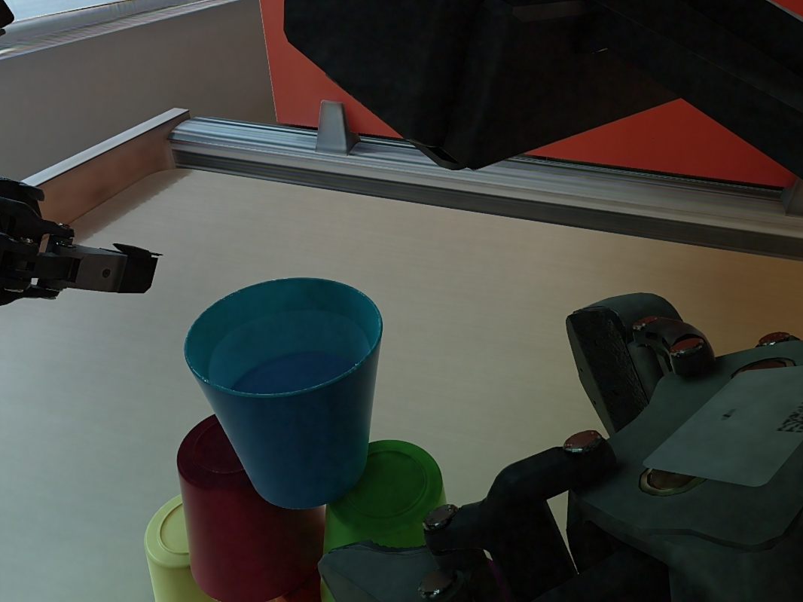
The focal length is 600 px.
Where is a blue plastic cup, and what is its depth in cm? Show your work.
Pixel: (276, 359)
Edges: (254, 284), (359, 478)
Size in the image = sqrt((359 - 254)^2 + (478 - 284)^2) = 221 px
Physical size ≈ 9.8 cm
Distance = focal length * physical size / size in the image = 600 * 9.8 / 221 = 26.6 cm
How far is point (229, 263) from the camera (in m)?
0.717
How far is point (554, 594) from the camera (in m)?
0.096
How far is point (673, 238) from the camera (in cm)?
83.6
